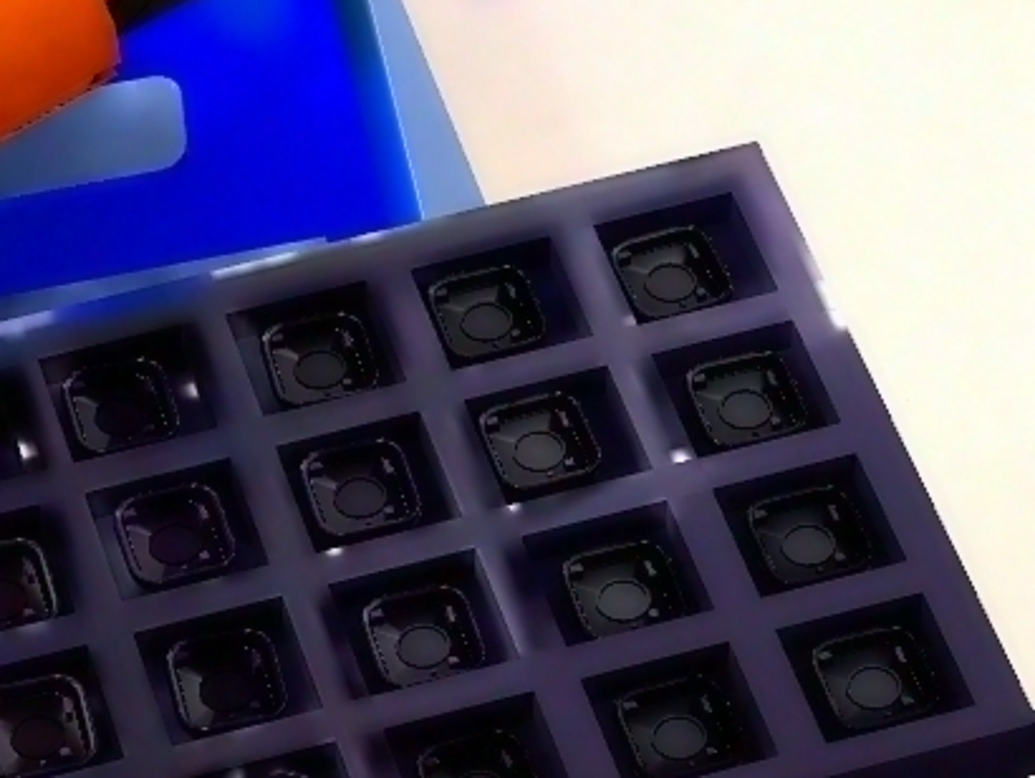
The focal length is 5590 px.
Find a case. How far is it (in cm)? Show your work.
Pixel: (152, 541)
Edge pixels: (121, 550), (229, 523)
Apparent span = √((229 - 121)² + (550 - 523)²) = 111 px
True span ≈ 4.8 cm
Depth = focal length × true span / apparent span = 5590 × 4.8 / 111 = 241.7 cm
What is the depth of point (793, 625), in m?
2.319
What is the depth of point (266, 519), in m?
2.372
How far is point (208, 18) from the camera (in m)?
2.884
